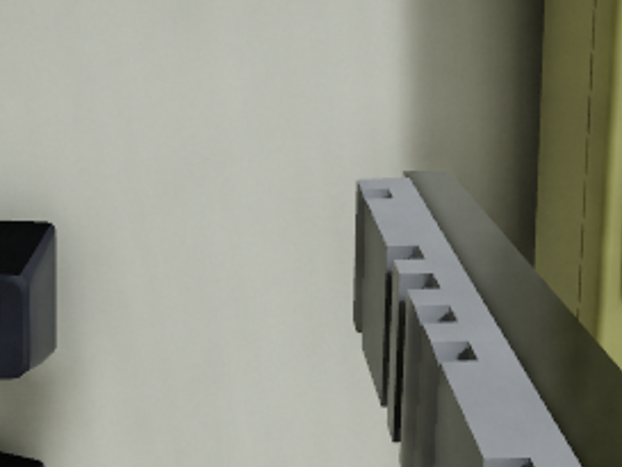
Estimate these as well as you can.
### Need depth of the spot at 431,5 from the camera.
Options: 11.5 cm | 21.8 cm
11.5 cm

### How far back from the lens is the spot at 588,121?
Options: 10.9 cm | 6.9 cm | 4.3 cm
10.9 cm

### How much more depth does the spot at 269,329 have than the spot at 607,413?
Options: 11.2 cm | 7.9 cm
7.9 cm

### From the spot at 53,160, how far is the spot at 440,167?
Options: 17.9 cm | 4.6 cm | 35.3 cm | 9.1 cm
4.6 cm

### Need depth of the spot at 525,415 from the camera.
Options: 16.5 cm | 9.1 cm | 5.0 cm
5.0 cm

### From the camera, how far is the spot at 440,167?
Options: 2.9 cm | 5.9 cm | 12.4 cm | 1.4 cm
12.4 cm

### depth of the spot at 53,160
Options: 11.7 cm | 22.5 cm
11.7 cm

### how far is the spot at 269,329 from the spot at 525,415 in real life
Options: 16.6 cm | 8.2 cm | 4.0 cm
8.2 cm

